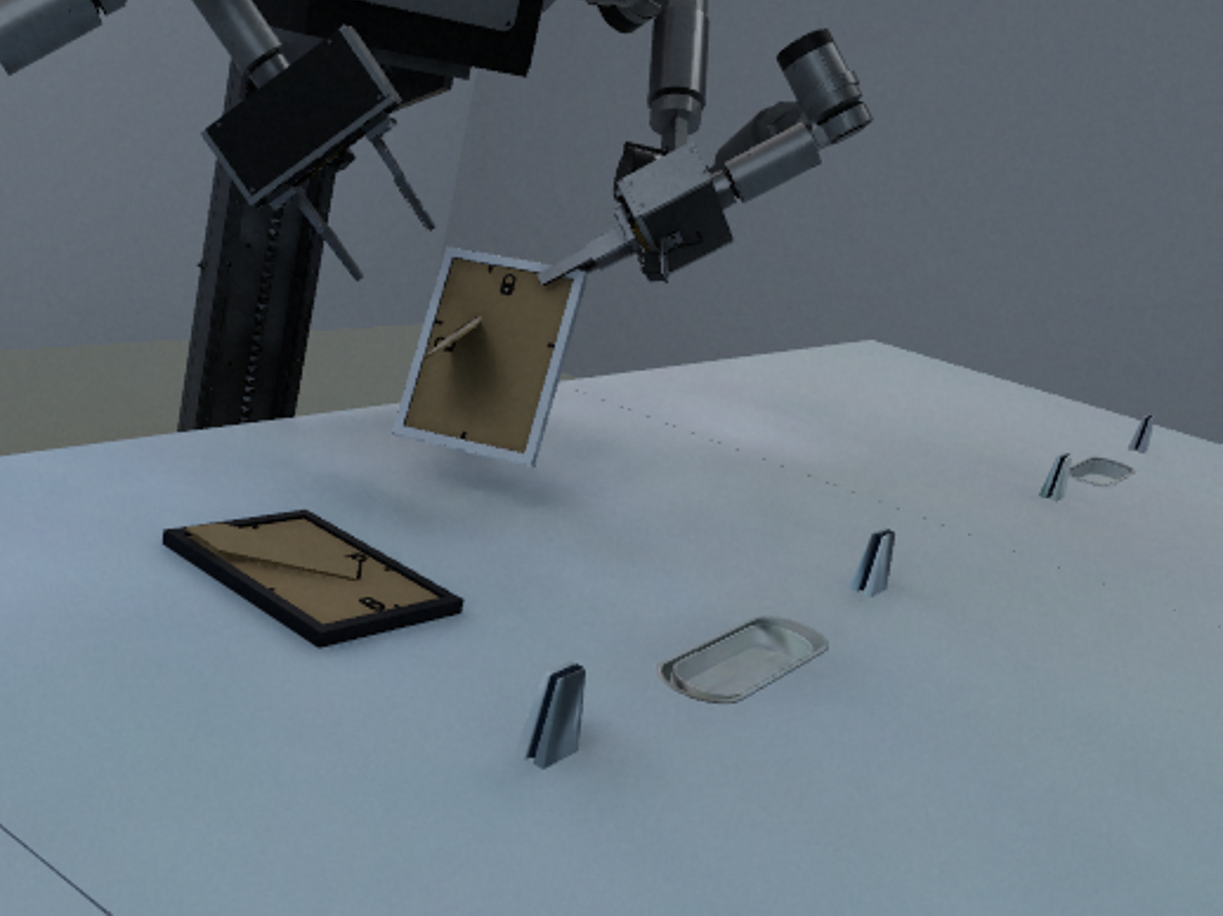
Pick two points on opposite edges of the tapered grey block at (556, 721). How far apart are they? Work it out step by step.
Actual size: about 6.9 cm
Opposite edges: (539, 766), (578, 665)
Size in the image = sqrt((578 - 539)^2 + (766 - 665)^2) = 108 px
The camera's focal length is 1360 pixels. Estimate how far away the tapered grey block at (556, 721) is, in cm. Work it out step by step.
Distance = focal length * actual size / size in the image = 1360 * 6.9 / 108 = 86.9 cm
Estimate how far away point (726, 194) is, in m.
1.289
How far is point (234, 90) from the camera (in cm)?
164.7
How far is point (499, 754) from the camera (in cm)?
88.2
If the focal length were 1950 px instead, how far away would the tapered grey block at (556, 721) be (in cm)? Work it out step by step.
Distance = focal length * actual size / size in the image = 1950 * 6.9 / 108 = 124.6 cm
